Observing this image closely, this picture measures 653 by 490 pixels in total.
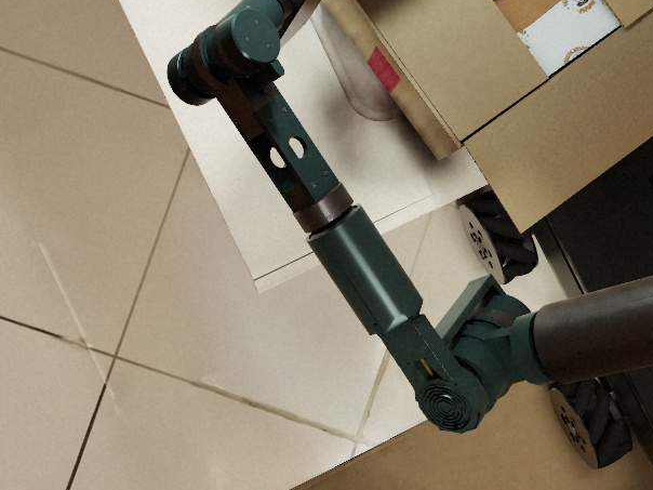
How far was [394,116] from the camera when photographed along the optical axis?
1.298 meters

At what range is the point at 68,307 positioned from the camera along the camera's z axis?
199.8cm

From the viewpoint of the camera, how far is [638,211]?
5.996 ft

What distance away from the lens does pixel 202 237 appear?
2024 mm

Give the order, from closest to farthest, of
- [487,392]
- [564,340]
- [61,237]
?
[564,340] → [487,392] → [61,237]

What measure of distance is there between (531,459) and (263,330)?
53.3 cm

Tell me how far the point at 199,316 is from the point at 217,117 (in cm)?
78.5

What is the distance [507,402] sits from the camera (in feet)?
6.725

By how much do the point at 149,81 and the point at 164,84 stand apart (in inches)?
30.21

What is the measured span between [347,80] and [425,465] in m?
0.949

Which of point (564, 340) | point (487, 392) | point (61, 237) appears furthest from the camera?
point (61, 237)

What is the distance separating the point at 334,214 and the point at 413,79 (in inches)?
12.85

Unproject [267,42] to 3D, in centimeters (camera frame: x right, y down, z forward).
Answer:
(-4.5, -15.3, 85.9)

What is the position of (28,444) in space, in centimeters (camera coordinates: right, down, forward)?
(-51.5, 34.4, 198.0)

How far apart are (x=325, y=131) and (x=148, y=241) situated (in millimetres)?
795

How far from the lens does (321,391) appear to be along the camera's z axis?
2027 mm

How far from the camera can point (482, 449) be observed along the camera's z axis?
80.38 inches

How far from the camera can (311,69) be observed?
4.260 feet

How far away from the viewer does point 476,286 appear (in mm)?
1016

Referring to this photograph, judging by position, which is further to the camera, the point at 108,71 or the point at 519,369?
the point at 108,71

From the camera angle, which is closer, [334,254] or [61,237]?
[334,254]

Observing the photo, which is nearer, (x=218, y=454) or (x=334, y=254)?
(x=334, y=254)

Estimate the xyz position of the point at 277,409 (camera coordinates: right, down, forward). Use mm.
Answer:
(-87, 290, 2019)
